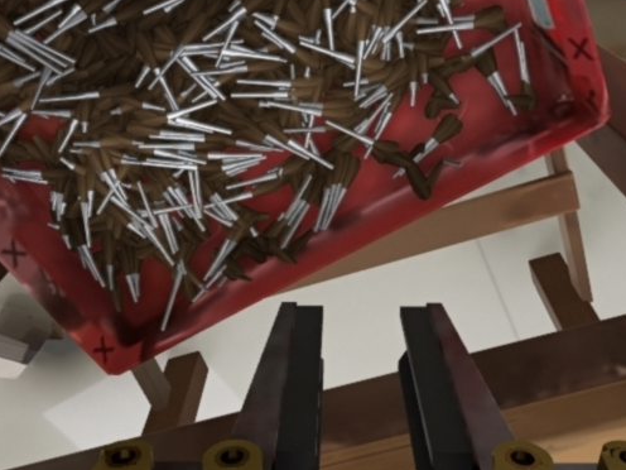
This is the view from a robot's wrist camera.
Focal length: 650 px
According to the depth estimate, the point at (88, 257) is 401 mm from the camera.
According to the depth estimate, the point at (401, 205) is 382 mm from the camera.
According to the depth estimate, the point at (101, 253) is 409 mm from the camera.
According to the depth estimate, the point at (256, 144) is 372 mm from the camera.
